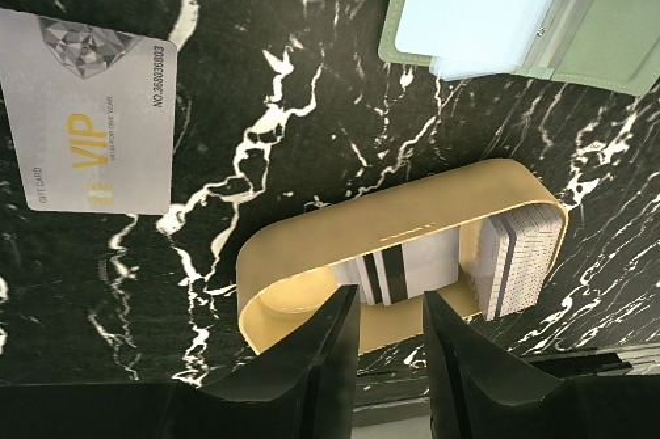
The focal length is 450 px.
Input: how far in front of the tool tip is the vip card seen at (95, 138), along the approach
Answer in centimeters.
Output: 7 cm.
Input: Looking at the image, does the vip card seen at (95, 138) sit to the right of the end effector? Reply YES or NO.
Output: NO.
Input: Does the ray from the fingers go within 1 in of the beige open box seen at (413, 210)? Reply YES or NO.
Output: NO.
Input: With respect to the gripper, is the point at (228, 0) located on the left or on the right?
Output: Left.
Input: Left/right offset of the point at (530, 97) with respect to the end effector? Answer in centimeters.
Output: Right 8 cm.
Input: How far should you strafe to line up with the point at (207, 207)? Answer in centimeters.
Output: Left 9 cm.
